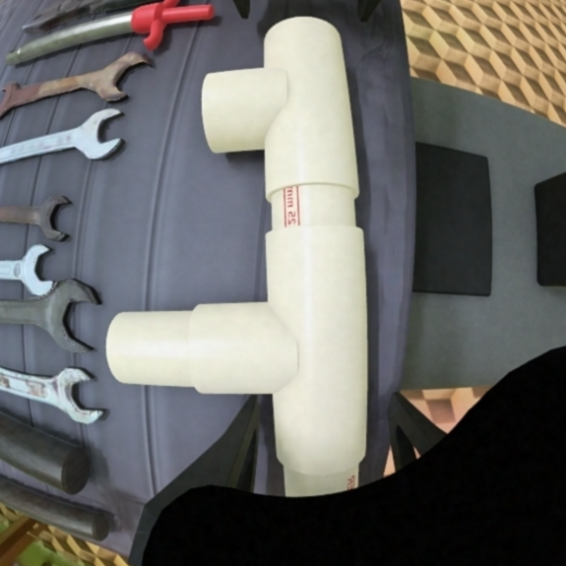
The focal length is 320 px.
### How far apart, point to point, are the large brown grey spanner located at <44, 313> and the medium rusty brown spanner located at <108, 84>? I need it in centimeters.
13.4

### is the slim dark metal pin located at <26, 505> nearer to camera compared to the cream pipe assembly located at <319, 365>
Nope.

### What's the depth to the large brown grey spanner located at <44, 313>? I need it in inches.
5.5

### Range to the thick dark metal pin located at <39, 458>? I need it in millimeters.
117

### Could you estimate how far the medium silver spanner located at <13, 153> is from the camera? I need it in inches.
5.6

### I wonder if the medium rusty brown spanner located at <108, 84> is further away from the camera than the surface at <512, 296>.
Nope.

